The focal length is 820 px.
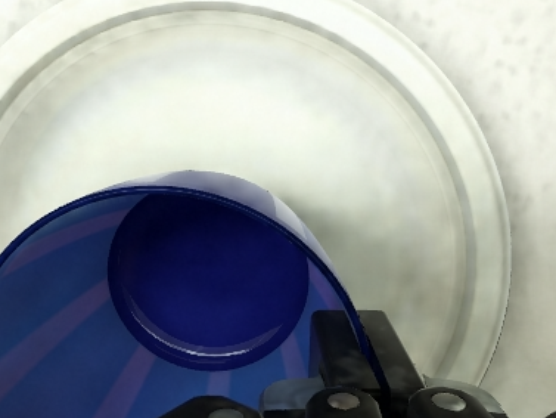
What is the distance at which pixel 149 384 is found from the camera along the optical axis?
21.0cm

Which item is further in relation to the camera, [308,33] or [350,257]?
[350,257]

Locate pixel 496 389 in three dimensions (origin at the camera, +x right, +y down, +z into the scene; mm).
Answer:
(73, 61, 281)

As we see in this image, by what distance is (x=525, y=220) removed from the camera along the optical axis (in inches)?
10.47

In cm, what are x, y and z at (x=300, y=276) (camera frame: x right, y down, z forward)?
(0.6, 1.8, 21.6)

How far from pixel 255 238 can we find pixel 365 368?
0.08m

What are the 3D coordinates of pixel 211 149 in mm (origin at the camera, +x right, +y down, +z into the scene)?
(-21, -18, 252)

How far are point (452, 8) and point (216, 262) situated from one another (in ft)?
0.35

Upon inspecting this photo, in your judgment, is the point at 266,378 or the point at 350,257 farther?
the point at 350,257

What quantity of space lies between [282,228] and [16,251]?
50 mm

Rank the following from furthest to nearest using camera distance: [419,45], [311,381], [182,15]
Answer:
[419,45] > [182,15] > [311,381]

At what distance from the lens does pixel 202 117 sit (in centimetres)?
25.0

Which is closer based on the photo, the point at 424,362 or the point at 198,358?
the point at 198,358

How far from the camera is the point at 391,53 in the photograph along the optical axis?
227mm

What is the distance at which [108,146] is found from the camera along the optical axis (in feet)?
0.83

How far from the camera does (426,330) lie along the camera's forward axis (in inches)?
10.04

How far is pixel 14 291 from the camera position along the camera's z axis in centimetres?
16.4

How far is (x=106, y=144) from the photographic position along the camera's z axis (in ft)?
0.83

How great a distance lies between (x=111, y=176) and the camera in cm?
25.5

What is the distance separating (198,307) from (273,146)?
5.9 centimetres

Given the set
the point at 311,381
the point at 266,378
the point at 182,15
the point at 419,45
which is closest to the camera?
the point at 311,381

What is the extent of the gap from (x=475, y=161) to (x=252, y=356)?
82mm

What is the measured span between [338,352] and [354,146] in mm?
113
